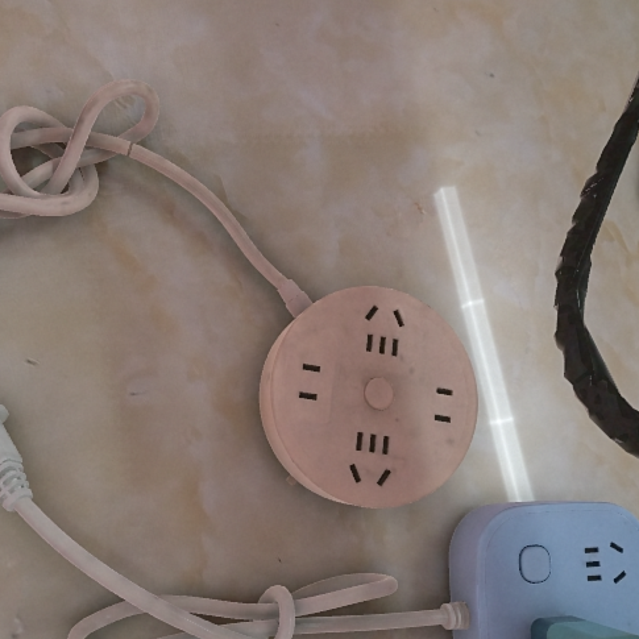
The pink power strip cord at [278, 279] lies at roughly 12.8 inches from the camera.
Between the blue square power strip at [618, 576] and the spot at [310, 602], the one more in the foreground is the spot at [310, 602].
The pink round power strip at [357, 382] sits 12.3 inches from the camera.
